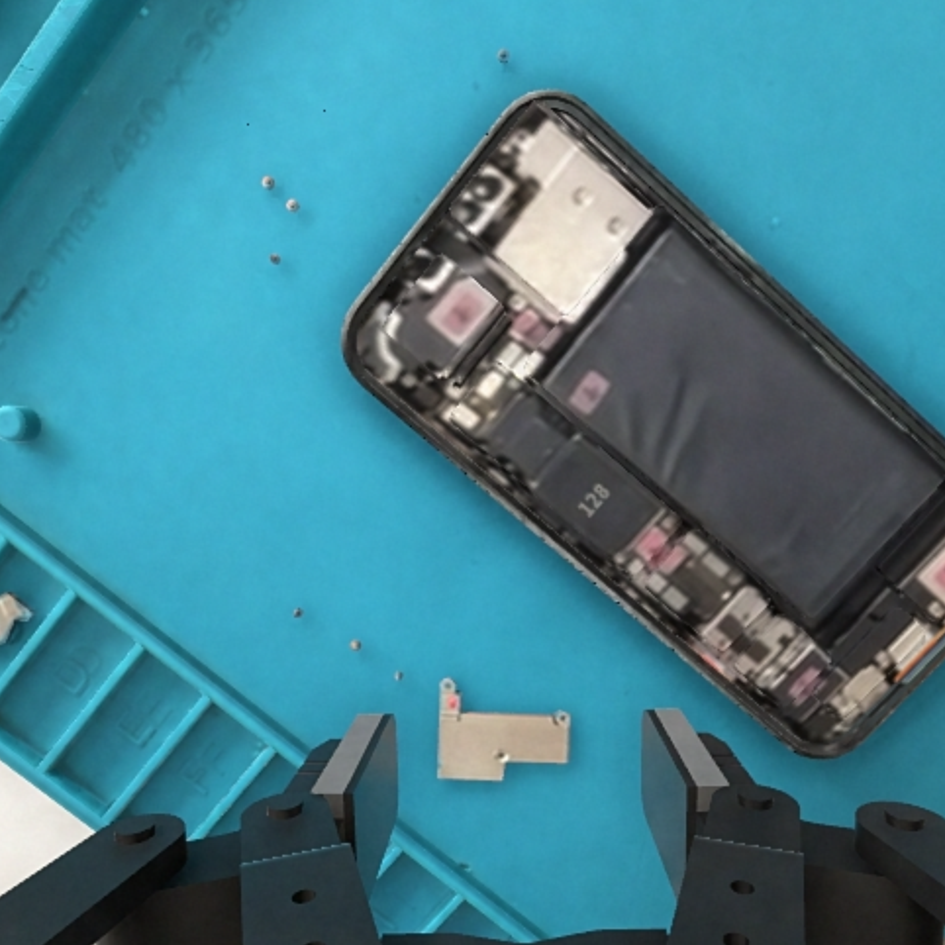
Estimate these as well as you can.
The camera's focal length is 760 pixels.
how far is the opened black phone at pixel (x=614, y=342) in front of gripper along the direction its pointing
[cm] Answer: 2.3 centimeters
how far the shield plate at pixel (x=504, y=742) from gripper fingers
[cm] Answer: 3.1 centimeters
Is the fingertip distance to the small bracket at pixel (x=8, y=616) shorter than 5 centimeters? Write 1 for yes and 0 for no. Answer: 0
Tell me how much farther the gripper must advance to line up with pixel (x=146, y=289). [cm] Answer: 3.2 centimeters
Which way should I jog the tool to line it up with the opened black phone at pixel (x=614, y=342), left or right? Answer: Right
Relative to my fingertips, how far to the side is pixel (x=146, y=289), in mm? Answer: Left: 81 millimeters
